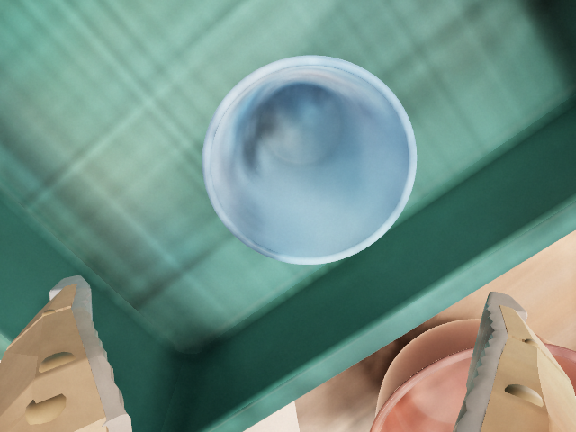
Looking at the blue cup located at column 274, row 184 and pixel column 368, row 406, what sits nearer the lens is the blue cup located at column 274, row 184.
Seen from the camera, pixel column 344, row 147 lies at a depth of 0.240 meters.
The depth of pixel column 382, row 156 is 0.195 meters.
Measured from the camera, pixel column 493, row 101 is 0.243 meters away.
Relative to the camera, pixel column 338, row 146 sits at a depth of 0.245 meters.
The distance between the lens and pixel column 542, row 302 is 0.294 meters.
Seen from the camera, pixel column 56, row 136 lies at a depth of 0.248 meters.
